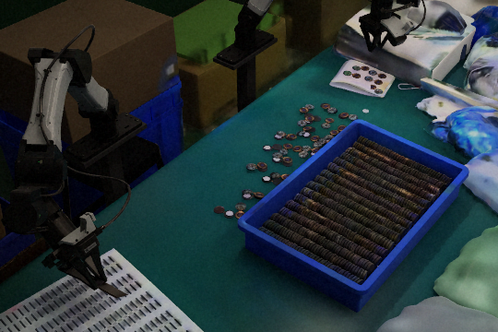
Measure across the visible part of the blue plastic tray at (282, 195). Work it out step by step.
Physical size ≈ 31.1 cm
Opposite edges: (304, 163), (409, 252)
Size in the image = sqrt((409 - 304)^2 + (252 - 163)^2) = 138 px
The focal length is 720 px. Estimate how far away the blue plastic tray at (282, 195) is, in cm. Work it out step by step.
Depth = focal length * physical size / size in the image = 720 * 31.1 / 138 = 162.3 cm
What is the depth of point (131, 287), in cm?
141.3
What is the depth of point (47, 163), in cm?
129.9
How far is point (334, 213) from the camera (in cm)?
156.0
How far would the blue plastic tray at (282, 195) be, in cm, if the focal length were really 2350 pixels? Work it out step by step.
Depth = focal length * physical size / size in the image = 2350 * 31.1 / 138 = 529.6 cm
